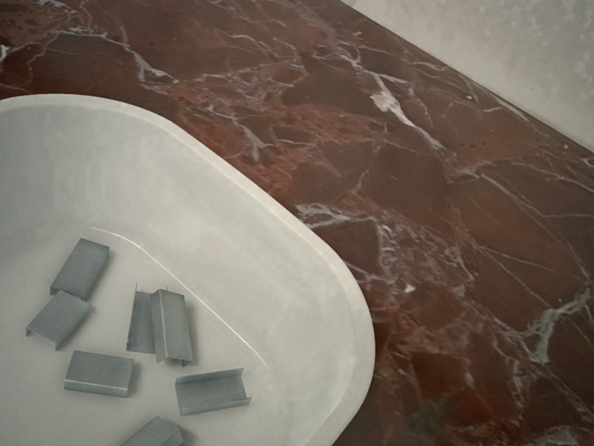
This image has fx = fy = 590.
(1) Estimate how far point <4, 334> lies from the grey staples at pixel <176, 345> in the physical scene.
Solution: 6.3cm
(2) Estimate how far point <407, 190> lies from point <435, 33> in the physical scene.
Solution: 22.7cm
(3) Estimate how far point <261, 313> lies from point <10, 250> in the physical scene.
Solution: 10.6cm
